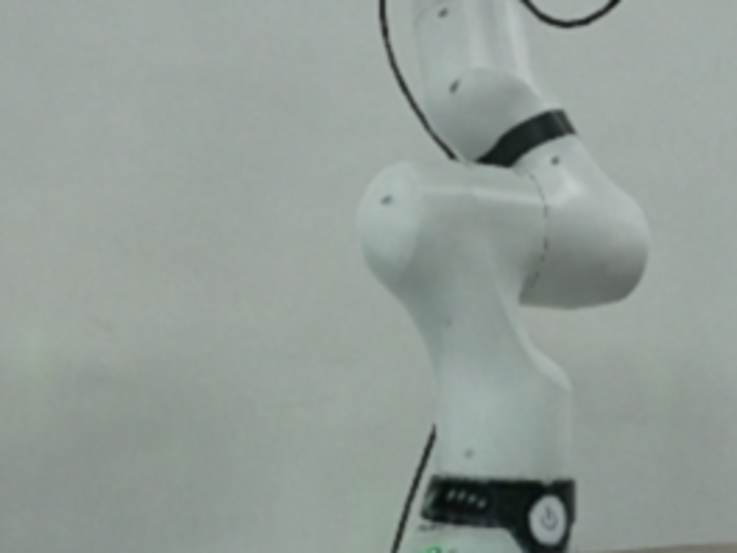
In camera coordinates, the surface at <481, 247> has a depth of eight hundred ninety-three millimetres.
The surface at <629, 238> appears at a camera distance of nine hundred fifty-eight millimetres.
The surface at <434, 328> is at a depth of nine hundred seventeen millimetres.
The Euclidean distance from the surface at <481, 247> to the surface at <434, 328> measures seventy-four millimetres.
